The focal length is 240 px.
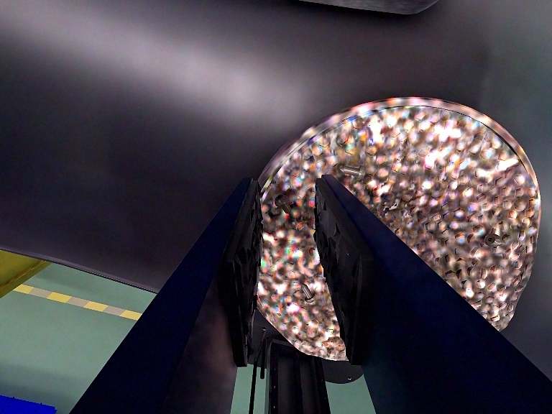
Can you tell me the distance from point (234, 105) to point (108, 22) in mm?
60

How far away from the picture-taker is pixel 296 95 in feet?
0.361

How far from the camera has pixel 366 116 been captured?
0.293 ft

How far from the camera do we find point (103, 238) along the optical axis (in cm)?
13.8

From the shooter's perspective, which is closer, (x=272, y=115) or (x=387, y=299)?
(x=387, y=299)

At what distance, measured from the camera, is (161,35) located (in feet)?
0.336

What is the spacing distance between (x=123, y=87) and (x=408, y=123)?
0.123 meters

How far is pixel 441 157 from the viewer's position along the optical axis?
98 mm

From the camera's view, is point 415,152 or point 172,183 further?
point 172,183

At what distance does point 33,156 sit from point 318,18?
150 mm

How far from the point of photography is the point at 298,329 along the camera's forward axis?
0.117 meters

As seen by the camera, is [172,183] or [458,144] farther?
[172,183]

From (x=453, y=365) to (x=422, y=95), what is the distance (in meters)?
0.120

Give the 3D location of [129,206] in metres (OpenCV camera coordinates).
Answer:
(-0.079, 0.000, 0.130)

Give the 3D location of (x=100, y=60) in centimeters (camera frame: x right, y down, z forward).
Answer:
(-7.7, -6.4, 10.6)

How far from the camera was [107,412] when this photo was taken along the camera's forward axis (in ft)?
0.062

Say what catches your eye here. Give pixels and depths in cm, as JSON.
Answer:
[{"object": "screw", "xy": [361, 174], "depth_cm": 8.9}]

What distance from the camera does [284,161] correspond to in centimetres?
11.8
